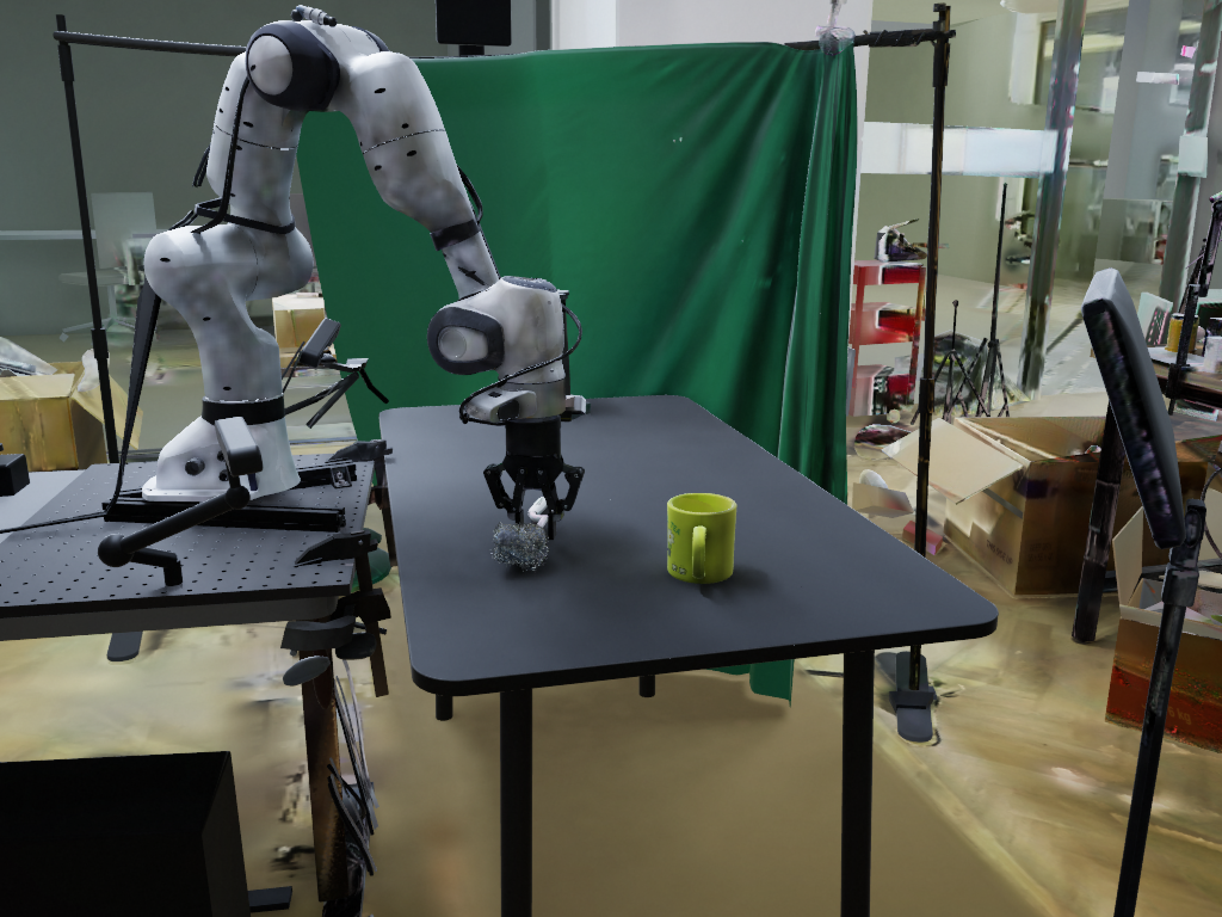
(1) Is the breadth of the yellow-green mug seen at [698, 517] smaller than 0.05 metres? True or false?
Solution: False
